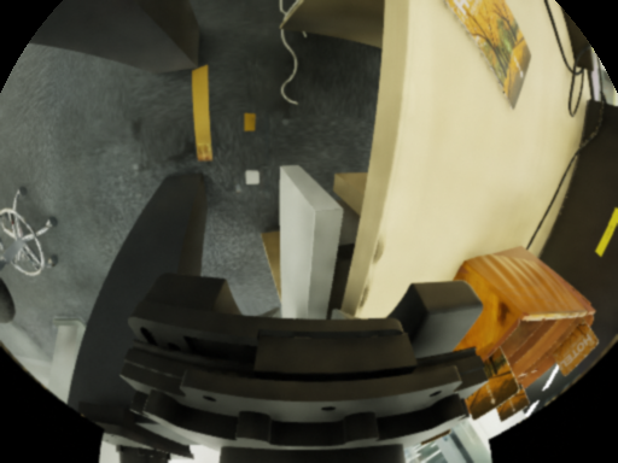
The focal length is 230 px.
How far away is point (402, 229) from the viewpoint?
0.10 metres

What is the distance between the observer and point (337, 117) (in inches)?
30.76

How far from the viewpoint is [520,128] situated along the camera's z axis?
99 mm

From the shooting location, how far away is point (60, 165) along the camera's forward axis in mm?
486

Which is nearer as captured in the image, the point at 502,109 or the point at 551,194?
the point at 502,109

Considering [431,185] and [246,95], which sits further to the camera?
[246,95]

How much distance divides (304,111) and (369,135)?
0.947ft

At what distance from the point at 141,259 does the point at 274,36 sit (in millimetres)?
737

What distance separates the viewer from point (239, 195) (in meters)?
0.82

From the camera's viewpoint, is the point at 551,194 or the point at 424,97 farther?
the point at 551,194

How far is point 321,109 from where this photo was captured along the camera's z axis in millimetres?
748

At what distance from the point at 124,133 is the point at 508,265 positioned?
3.119 ft

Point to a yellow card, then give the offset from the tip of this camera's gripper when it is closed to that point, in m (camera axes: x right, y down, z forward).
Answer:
(505, 68), offset (0.106, -0.145, -0.089)

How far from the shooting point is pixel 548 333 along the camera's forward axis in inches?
4.80

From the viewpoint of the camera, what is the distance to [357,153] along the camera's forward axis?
88.7 centimetres

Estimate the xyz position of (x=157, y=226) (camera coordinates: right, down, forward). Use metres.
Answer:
(-0.321, -0.012, 0.423)

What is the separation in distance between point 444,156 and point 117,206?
97.1cm

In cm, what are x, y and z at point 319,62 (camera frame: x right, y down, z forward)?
(3.5, -57.9, 65.0)
